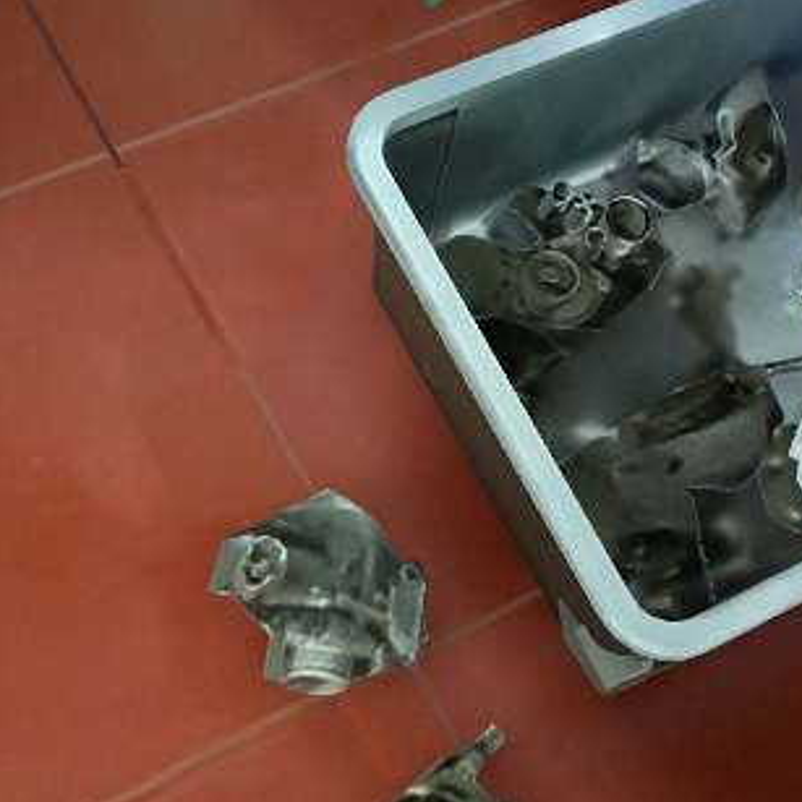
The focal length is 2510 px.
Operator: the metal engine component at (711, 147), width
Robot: ~0.3 feet
